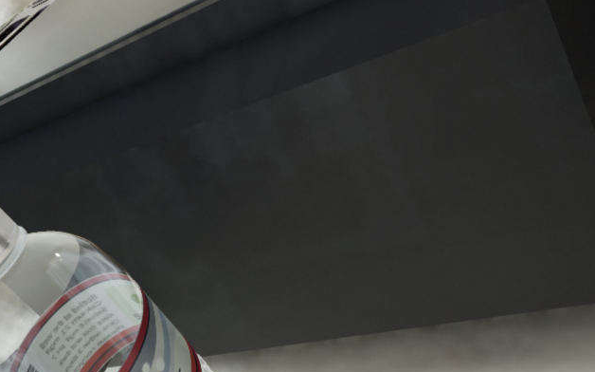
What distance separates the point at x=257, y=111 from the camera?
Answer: Estimated at 8.2 inches.
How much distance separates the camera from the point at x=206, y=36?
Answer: Approximately 8.6 inches.
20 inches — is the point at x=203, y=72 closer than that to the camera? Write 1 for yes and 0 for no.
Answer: 1
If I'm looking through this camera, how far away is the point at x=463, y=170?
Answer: Maybe 8.2 inches.
